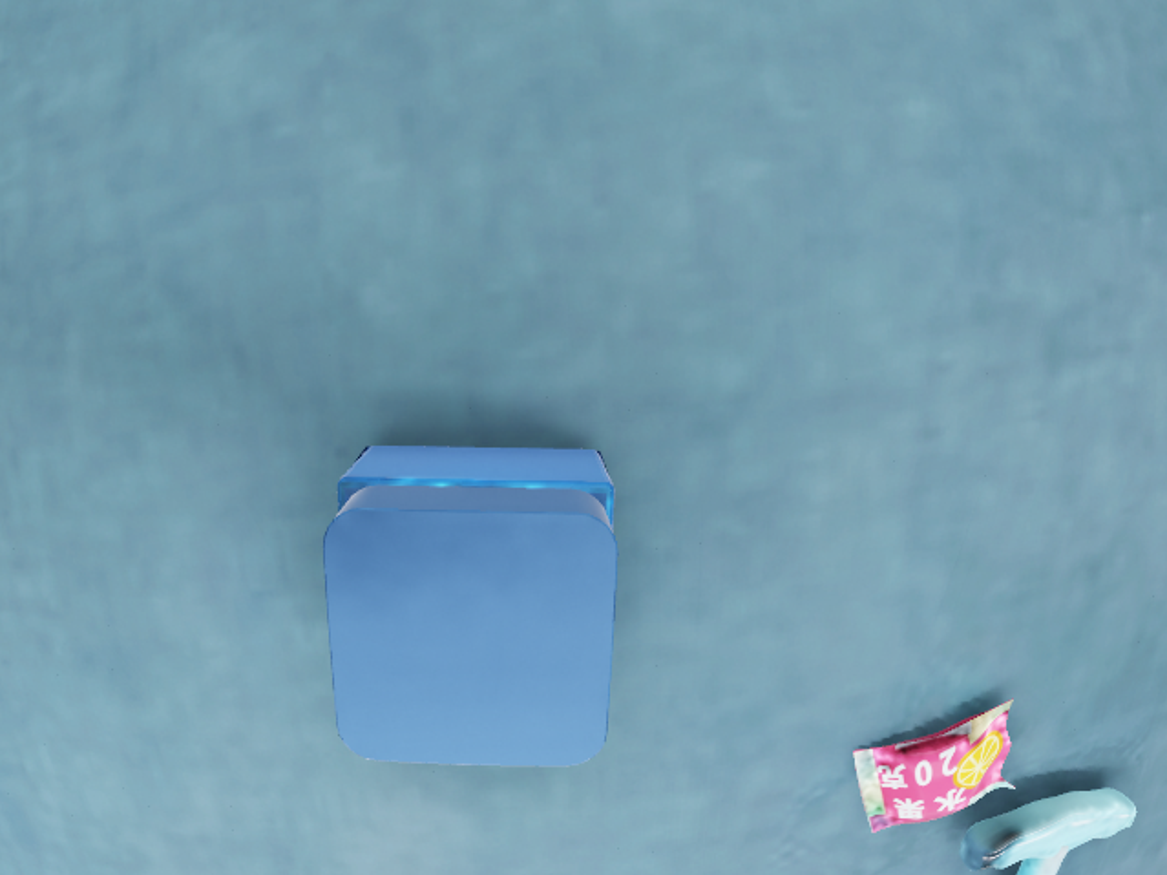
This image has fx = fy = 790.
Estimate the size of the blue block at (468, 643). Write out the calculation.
Real span ~ 7.8 cm
Edge pixels: (467, 765), (472, 447)
Span in the image = sqrt((472 - 467)**2 + (765 - 447)**2) = 318 px
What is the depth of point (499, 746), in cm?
16.6
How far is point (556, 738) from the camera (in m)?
0.17
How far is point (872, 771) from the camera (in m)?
0.23
